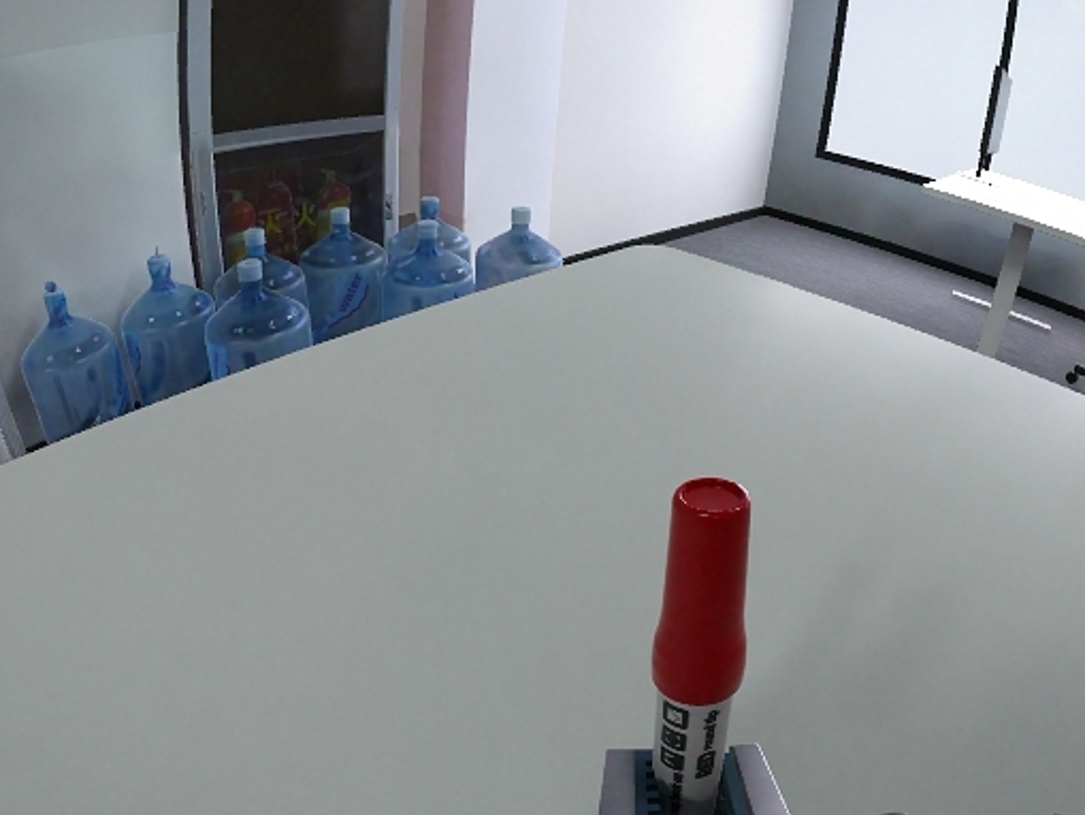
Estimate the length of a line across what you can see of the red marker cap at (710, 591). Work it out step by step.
Real span ~ 1.1 cm
Edge pixels: (662, 590), (745, 593)
Apparent span = sqrt((745 - 662)**2 + (593 - 590)**2) = 83 px
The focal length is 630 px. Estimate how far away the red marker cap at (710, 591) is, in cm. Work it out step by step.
Distance from the camera = focal length * real span / apparent span = 630 * 1.1 / 83 = 8.3 cm
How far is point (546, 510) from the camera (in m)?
0.30
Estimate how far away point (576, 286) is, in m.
0.58
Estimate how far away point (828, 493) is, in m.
0.33
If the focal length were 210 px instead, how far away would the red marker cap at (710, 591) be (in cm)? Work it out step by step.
Distance from the camera = focal length * real span / apparent span = 210 * 1.1 / 83 = 2.8 cm
